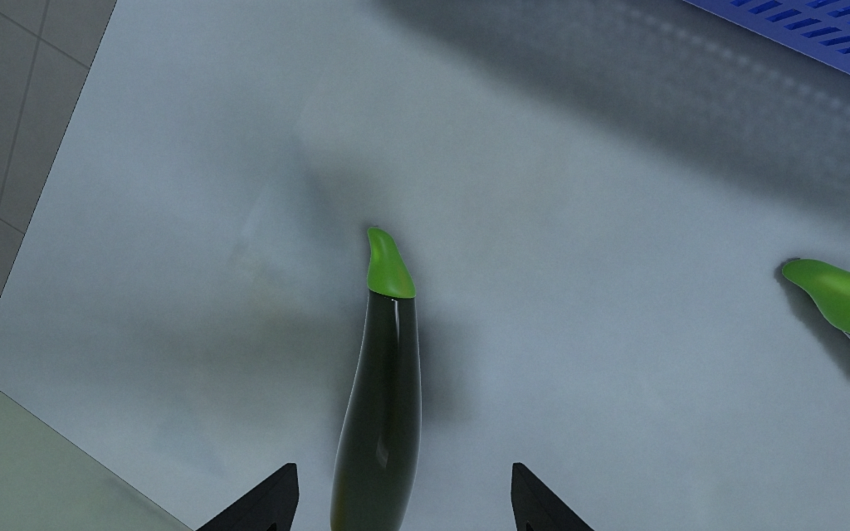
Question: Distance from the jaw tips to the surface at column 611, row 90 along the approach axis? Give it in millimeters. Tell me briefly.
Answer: Estimated 69 mm.

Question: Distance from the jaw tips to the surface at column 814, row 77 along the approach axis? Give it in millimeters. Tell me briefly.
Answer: Estimated 59 mm.

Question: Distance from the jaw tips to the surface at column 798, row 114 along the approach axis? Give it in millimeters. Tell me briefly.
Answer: Estimated 60 mm.

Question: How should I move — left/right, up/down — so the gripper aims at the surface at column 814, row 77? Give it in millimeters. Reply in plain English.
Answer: 173 mm to the right and 141 mm up to line up with the surface at column 814, row 77.

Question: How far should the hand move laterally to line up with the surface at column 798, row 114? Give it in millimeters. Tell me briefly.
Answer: About 170 mm to the right.

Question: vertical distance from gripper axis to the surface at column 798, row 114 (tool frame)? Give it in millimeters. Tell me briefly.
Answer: Target offset 126 mm up.

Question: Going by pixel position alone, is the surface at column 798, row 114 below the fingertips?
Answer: No.

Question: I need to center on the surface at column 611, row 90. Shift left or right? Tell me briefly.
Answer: It's right for the surface at column 611, row 90.

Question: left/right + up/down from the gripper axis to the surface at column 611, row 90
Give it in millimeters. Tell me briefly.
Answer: Go 92 mm to the right and 139 mm up.

